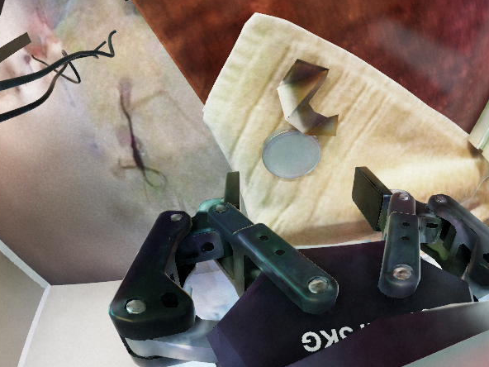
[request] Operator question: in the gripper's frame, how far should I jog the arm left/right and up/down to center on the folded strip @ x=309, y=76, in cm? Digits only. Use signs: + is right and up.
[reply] +0.9, +5.8
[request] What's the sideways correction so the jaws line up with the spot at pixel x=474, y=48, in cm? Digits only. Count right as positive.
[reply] +14.5
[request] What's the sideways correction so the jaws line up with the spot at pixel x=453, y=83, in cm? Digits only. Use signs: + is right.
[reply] +13.2
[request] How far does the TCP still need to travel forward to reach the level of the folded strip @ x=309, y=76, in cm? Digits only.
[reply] 2.3
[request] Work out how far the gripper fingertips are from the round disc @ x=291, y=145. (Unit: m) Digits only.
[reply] 0.036
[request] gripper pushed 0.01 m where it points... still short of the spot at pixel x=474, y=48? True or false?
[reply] True
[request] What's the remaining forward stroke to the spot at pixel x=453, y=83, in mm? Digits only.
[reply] 32
